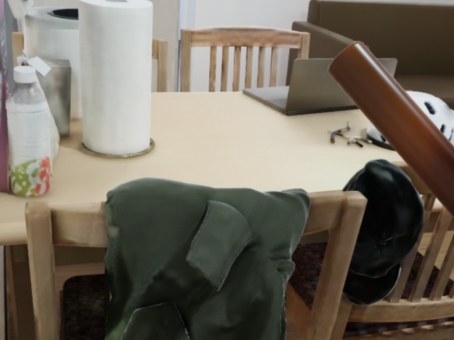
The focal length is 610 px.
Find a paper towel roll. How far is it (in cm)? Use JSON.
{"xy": [121, 60], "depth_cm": 113.1}
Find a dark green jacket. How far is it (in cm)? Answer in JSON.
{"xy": [192, 325], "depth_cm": 78.3}
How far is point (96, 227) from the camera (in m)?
0.788
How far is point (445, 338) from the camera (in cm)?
135.7
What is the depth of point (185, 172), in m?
1.181
